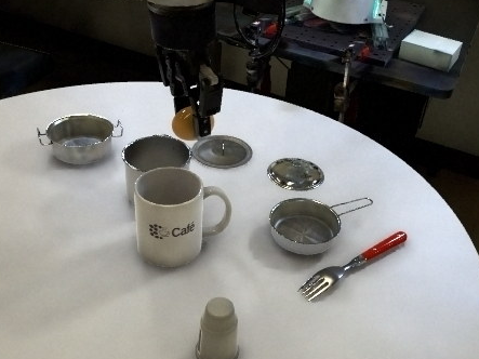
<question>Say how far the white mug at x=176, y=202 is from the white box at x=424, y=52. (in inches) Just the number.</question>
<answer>24.7</answer>
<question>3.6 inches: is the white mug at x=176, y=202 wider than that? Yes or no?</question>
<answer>Yes.</answer>
